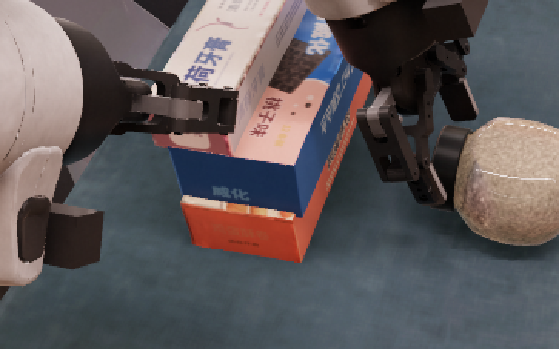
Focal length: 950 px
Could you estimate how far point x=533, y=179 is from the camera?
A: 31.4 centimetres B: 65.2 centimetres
B
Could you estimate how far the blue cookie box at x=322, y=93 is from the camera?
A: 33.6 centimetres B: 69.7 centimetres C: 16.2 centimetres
B
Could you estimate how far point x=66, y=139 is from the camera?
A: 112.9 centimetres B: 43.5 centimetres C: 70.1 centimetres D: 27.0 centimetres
B
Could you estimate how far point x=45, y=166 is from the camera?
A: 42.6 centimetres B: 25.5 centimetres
A
